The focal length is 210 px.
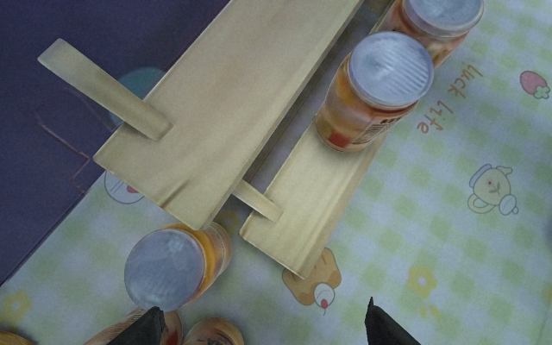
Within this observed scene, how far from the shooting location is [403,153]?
0.266 metres

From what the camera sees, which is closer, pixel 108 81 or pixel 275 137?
pixel 108 81

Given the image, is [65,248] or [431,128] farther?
[431,128]

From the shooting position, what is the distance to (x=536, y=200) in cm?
25.7

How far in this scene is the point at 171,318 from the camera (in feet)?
0.676

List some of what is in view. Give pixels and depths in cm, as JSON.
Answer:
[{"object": "orange jar", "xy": [348, 117], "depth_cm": 15.7}]

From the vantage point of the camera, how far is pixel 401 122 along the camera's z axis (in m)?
0.275

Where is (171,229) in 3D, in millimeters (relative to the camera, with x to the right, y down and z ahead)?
(-78, 43, 152)

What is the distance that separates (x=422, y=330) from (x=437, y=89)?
0.303 metres

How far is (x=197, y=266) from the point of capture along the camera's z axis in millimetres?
147

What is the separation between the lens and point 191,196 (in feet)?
0.382

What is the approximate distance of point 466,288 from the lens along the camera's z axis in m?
0.233

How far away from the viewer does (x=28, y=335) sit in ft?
0.697

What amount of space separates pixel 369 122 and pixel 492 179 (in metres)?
0.240

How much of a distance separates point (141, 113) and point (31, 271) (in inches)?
10.42

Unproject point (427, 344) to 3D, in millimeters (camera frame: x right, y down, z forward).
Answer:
(162, 184, 220)

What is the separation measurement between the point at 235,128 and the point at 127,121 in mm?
57

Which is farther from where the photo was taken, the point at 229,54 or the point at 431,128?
the point at 431,128
